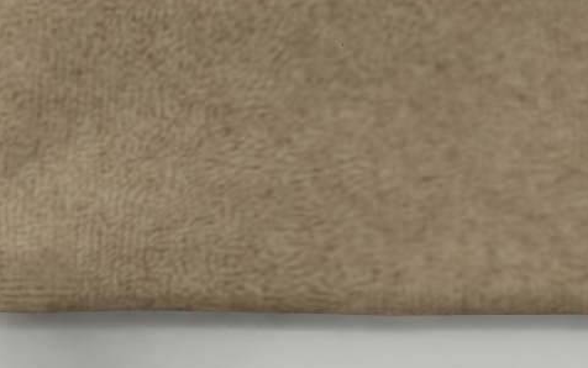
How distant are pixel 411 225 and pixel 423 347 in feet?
0.098

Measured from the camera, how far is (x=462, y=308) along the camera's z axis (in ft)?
0.645

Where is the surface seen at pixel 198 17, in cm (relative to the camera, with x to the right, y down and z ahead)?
(-2.5, -4.3, 21.6)

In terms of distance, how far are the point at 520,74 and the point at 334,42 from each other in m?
0.046

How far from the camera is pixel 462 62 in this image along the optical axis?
0.211 m

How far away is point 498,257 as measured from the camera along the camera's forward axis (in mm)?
199

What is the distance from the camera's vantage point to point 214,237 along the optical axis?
201 millimetres

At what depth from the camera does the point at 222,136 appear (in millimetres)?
208

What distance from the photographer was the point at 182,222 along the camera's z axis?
20.2 centimetres

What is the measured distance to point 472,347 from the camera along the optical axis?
0.652ft

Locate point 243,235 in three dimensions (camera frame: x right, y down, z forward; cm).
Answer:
(-1.2, 1.3, 20.1)

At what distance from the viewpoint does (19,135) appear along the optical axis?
0.209 meters

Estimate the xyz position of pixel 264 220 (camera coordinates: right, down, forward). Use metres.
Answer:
(-0.007, 0.009, 0.202)

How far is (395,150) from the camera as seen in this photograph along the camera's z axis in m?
0.206
